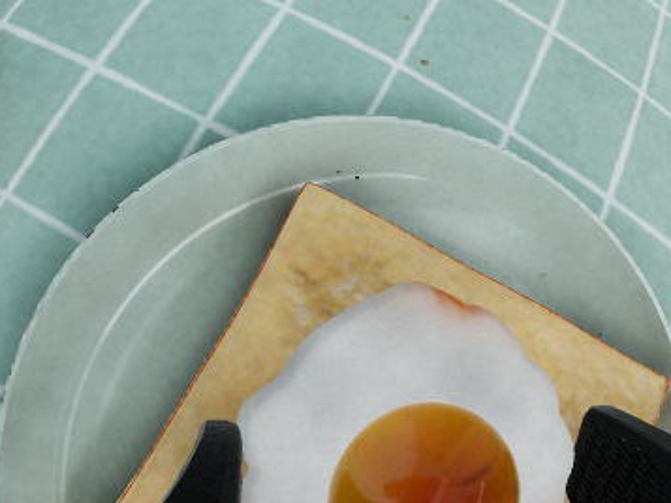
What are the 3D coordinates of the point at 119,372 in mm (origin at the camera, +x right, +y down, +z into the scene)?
(-54, 30, 150)

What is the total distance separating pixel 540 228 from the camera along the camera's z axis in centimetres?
17.1

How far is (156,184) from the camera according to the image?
0.144 meters

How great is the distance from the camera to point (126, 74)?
6.93 inches

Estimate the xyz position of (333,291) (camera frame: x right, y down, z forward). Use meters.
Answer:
(0.000, 0.009, 0.146)

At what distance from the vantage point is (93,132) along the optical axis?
0.558 feet

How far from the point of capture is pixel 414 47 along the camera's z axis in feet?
0.633

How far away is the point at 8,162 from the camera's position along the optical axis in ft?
0.538

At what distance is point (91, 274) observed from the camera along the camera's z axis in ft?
0.470

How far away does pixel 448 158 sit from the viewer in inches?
6.53

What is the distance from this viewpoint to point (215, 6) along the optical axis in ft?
0.611

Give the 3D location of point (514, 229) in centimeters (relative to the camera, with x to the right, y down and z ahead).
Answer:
(5.0, -0.7, 17.3)
